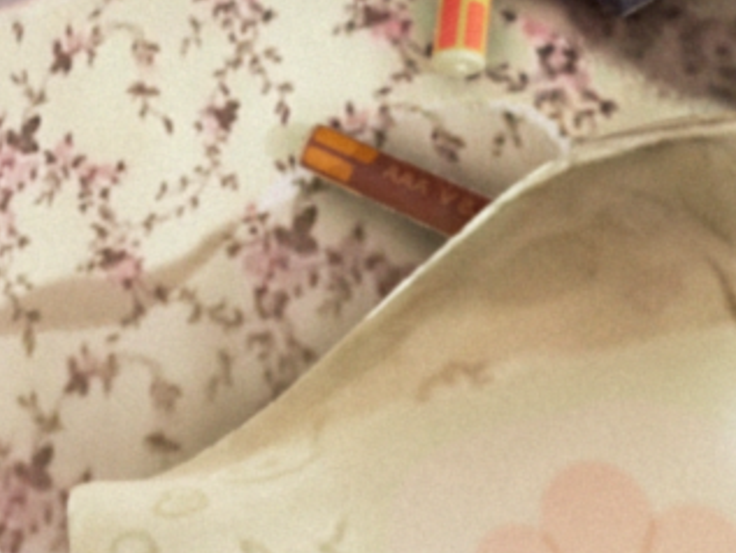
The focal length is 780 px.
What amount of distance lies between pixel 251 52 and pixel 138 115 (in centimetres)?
3.0

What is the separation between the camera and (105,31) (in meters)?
0.175

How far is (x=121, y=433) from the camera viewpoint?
162mm

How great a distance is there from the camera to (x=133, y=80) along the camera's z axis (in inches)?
6.81

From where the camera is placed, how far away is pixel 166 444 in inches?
6.32

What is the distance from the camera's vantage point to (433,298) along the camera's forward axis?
117 mm

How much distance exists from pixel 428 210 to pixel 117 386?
75 mm

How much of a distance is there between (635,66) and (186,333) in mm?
104

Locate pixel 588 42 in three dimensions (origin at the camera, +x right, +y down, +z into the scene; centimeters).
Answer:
(4.2, -4.7, 16.2)

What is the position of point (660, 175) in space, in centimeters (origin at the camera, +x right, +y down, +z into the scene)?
(3.9, -1.5, 11.8)

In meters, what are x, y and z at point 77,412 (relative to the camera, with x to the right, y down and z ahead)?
(-0.064, 0.030, 0.164)

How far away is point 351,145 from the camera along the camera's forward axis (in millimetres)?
154

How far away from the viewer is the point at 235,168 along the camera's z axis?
0.167 metres

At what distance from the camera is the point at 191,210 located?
167 millimetres

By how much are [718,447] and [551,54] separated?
0.090m

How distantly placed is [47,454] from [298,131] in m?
0.089

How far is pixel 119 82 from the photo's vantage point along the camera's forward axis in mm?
173
